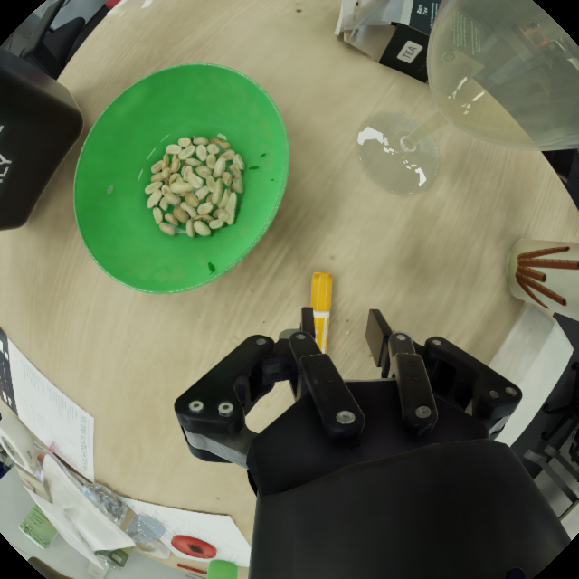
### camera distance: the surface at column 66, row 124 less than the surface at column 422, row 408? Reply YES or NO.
NO.

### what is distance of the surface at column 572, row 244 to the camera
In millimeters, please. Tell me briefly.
The surface at column 572, row 244 sits about 126 mm away.

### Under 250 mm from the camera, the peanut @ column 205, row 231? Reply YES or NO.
YES.

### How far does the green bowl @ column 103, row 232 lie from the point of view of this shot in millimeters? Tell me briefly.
Depth: 158 mm.

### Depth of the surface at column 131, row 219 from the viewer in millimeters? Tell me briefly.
Roughly 184 mm.

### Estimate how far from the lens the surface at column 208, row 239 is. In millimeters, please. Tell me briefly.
It's 198 mm away.

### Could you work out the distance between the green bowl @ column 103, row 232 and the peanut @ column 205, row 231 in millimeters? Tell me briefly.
Roughly 82 mm in a straight line.

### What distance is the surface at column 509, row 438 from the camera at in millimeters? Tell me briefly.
Close to 181 mm.

